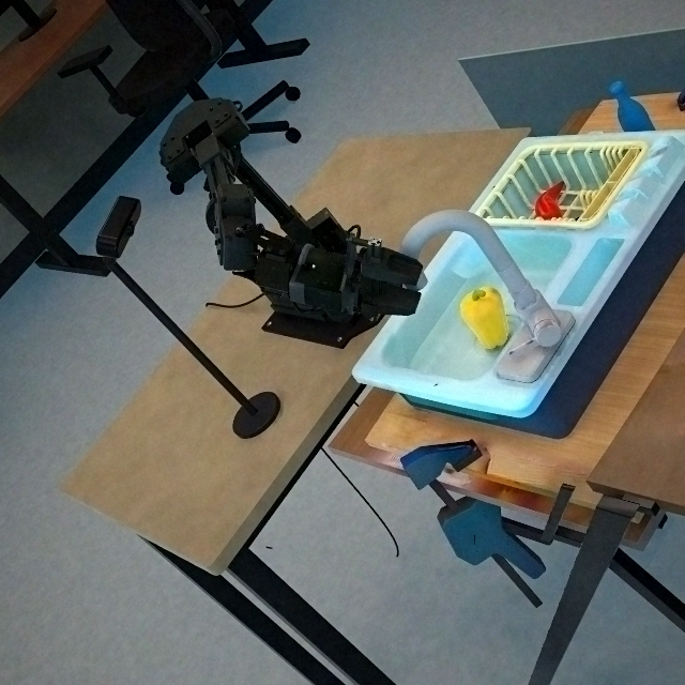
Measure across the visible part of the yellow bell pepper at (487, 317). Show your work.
Actual size ≈ 4.3 cm
Endpoints: (468, 326), (505, 310)
Apparent size = √((505 - 468)² + (326 - 310)²) = 40 px
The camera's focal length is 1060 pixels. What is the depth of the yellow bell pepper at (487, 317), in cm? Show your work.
Depth = focal length × actual size / apparent size = 1060 × 4.3 / 40 = 114.0 cm
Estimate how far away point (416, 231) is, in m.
0.95
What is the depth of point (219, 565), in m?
1.29
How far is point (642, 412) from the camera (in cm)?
90.9
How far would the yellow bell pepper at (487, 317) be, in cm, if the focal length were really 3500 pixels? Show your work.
Depth = focal length × actual size / apparent size = 3500 × 4.3 / 40 = 376.2 cm
